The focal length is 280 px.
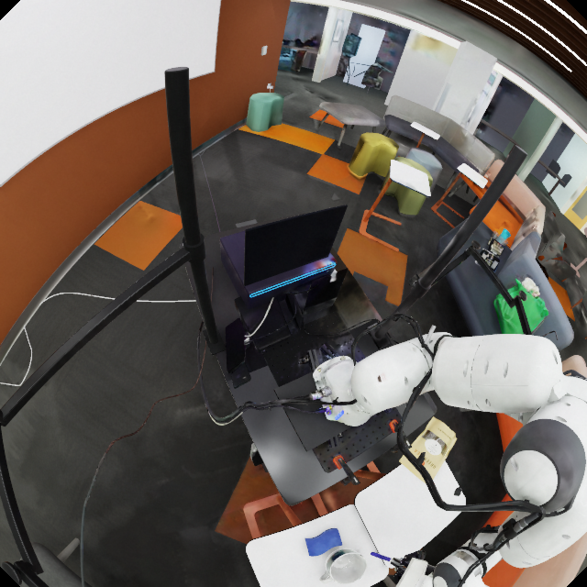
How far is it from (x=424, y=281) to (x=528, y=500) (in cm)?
58.6

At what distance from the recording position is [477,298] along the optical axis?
157.8cm

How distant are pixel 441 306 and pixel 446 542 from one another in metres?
1.823

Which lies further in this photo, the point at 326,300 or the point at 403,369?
the point at 326,300

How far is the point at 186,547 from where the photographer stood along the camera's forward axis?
3.015 ft

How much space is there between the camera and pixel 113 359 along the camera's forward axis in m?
1.406

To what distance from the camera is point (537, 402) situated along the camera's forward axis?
0.209 metres

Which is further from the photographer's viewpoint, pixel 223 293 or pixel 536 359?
pixel 223 293

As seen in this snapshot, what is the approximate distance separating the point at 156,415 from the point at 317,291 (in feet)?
3.739

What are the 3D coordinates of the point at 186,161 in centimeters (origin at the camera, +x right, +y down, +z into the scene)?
(-14.7, -18.1, 33.0)

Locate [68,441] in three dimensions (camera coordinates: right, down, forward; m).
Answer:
(-1.308, 0.860, 1.060)

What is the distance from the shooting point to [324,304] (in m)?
0.944

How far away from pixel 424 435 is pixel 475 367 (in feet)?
2.482

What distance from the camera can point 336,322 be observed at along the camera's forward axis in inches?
37.26

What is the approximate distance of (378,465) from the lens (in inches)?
52.75

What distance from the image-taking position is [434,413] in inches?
32.21

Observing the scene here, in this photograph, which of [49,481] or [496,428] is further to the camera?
[496,428]

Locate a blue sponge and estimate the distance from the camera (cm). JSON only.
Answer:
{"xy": [316, 546], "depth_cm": 60.5}
